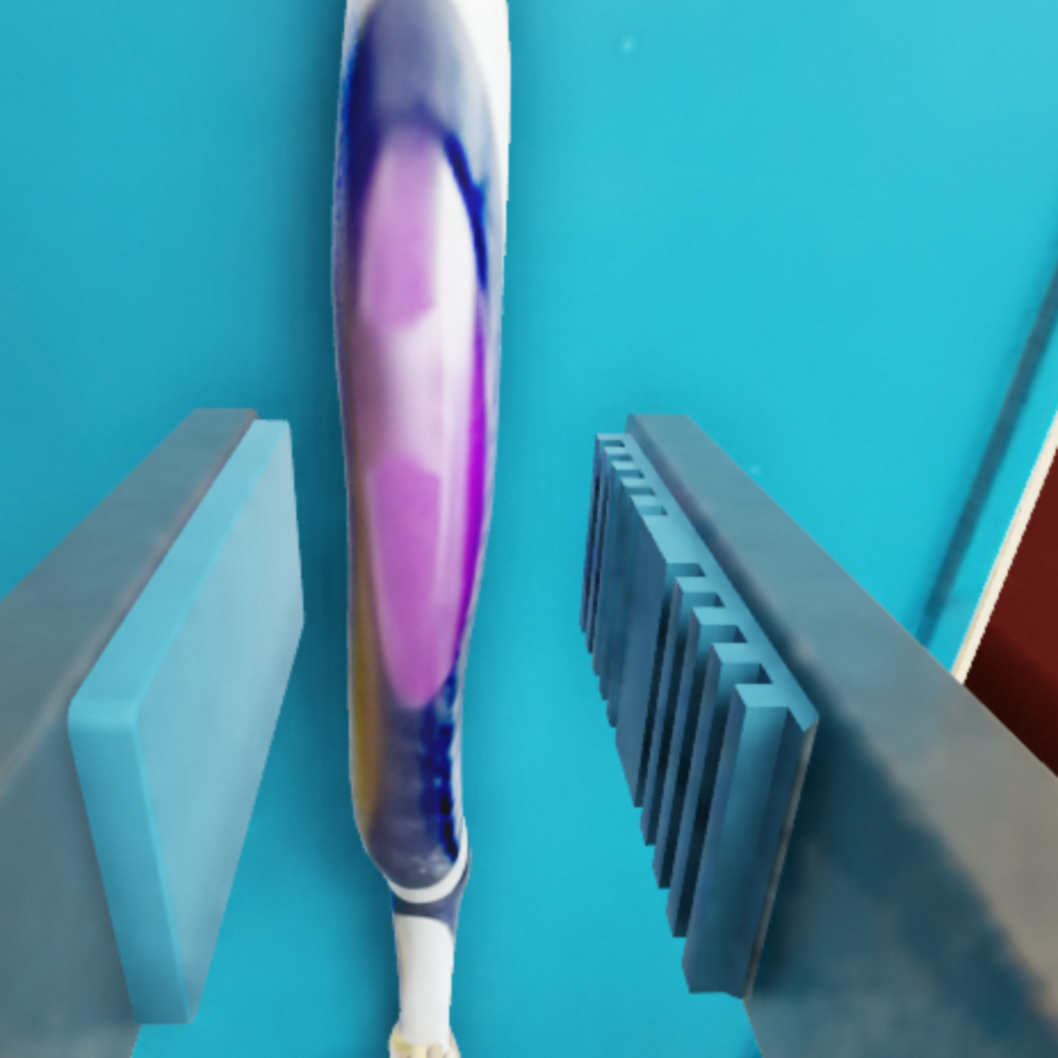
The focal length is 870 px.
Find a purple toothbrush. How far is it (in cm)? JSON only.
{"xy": [416, 352], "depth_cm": 8.7}
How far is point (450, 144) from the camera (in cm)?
7.9
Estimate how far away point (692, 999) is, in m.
0.155
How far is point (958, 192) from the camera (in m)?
0.095
